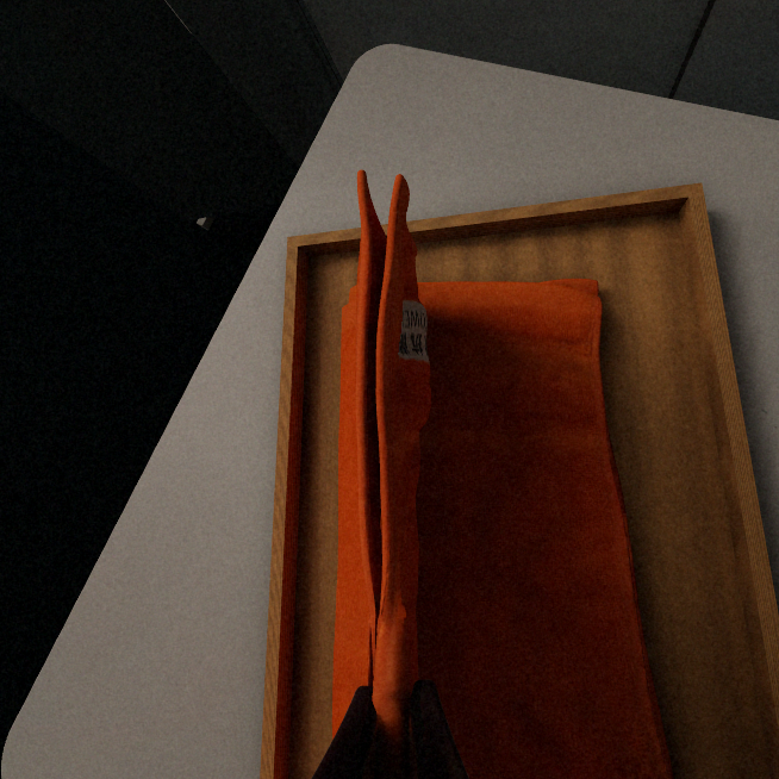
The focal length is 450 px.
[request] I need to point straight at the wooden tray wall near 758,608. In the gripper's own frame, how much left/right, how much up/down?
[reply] Shift 16.5 centimeters right and 3.8 centimeters down.
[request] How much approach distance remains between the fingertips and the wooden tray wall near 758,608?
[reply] Still 9.5 centimeters.
